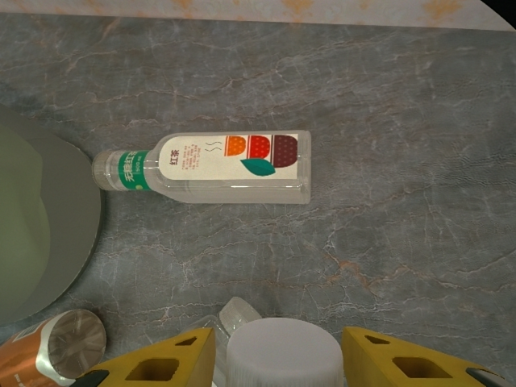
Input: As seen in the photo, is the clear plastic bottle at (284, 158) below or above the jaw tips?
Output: above
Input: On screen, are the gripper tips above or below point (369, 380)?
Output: above
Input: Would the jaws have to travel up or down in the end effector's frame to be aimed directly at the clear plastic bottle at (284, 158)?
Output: up
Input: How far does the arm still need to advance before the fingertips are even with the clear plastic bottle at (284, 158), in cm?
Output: 12.7
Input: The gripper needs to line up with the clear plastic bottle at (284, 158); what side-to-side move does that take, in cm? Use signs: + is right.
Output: 1.4
